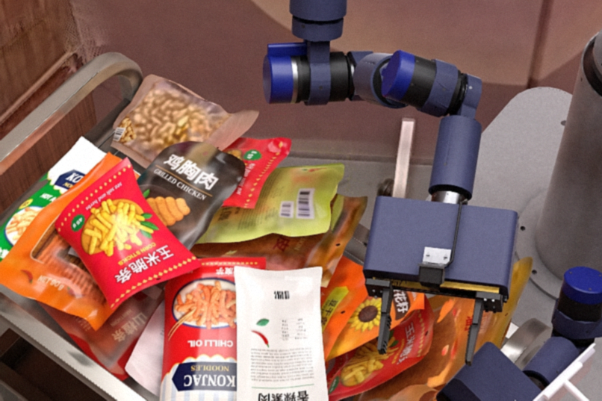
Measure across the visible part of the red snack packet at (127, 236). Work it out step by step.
Actual size ≈ 11.8 cm
Edges: (85, 266), (157, 216)
Size in pixels = √((157 - 85)² + (266 - 216)²) = 88 px
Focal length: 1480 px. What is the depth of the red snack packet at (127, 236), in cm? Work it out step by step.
Distance = focal length · actual size / size in pixels = 1480 · 11.8 / 88 = 198.5 cm
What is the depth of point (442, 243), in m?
1.507
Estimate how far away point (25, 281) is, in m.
2.011
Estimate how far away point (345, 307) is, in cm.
201.1
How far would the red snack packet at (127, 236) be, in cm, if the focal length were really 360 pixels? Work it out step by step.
Distance = focal length · actual size / size in pixels = 360 · 11.8 / 88 = 48.3 cm
